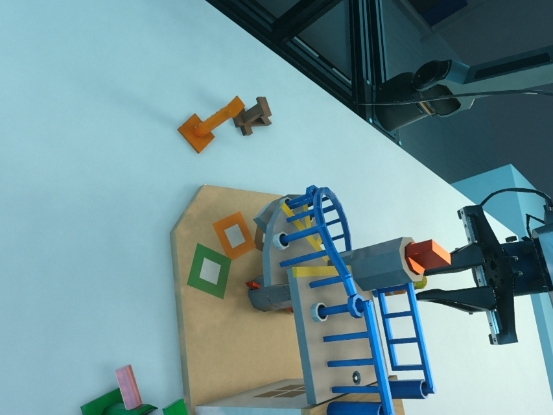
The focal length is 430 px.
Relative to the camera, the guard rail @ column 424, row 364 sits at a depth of 34cm.
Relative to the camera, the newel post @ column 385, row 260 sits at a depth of 36cm.
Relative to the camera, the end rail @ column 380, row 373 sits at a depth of 29cm.
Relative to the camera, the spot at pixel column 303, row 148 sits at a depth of 65cm.
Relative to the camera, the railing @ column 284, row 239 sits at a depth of 36cm.
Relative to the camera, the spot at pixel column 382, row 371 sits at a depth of 29cm.
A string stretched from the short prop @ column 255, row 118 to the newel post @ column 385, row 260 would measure 28cm.
